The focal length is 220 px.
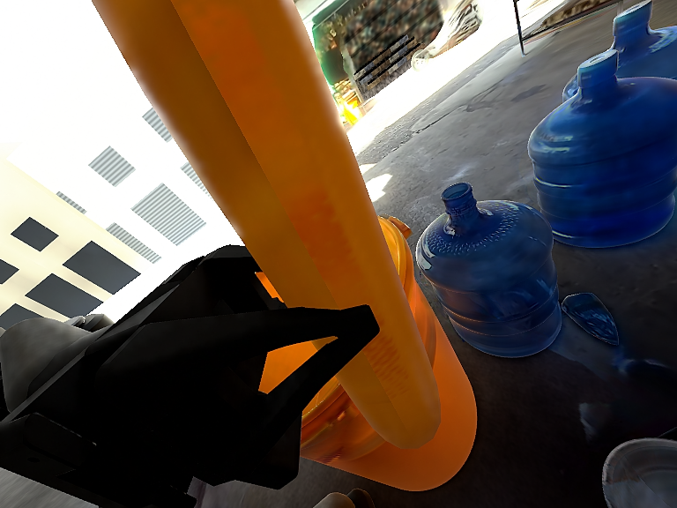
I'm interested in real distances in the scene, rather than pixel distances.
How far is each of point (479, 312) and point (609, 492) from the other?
0.280 metres

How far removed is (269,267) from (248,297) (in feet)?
0.214

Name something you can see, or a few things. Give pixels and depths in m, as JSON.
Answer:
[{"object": "blue water jug", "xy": [493, 256], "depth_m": 0.415}, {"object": "orange rod", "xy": [246, 68], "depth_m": 0.049}, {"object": "blue plastic scrap", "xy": [589, 314], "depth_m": 0.532}]

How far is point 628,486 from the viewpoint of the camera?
0.859 ft

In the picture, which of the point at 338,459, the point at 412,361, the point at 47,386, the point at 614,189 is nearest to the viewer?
the point at 47,386

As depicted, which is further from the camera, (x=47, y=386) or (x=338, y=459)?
(x=338, y=459)

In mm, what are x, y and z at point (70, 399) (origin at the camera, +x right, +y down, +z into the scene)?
(-83, 45, 69)

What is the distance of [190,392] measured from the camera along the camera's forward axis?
6.8 cm

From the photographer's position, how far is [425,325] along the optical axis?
345 millimetres

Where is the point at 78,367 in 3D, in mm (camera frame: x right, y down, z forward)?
(-86, 38, 74)

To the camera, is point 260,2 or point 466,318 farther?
point 466,318

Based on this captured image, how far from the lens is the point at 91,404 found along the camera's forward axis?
0.073m

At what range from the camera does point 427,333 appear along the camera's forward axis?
34.8 cm

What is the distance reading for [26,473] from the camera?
0.194 ft

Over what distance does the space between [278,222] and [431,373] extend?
0.117 m

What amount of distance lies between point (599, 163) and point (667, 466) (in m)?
0.566

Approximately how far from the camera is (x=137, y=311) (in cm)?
9.5

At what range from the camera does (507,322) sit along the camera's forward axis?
489 millimetres
